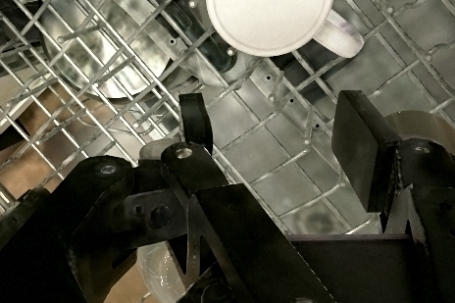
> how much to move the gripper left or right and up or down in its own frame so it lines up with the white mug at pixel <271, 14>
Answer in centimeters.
right: 3.6 cm, down: 1.6 cm
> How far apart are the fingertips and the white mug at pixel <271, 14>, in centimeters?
around 19.1 cm
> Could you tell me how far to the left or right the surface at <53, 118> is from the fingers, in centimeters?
left: 14.3 cm
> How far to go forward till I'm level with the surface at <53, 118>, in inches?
around 12.0 in
